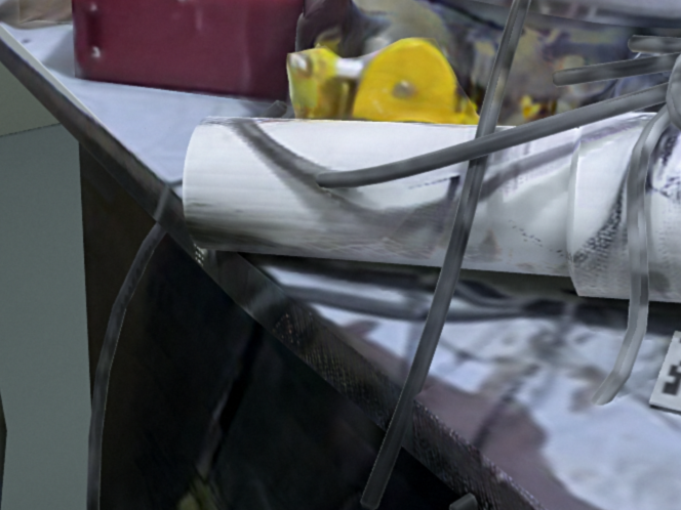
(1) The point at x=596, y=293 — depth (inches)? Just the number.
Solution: 15.7
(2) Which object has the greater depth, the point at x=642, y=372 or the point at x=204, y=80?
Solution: point at x=204, y=80
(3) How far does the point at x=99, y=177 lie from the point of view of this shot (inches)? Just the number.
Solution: 28.6
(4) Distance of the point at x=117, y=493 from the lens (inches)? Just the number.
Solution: 32.3
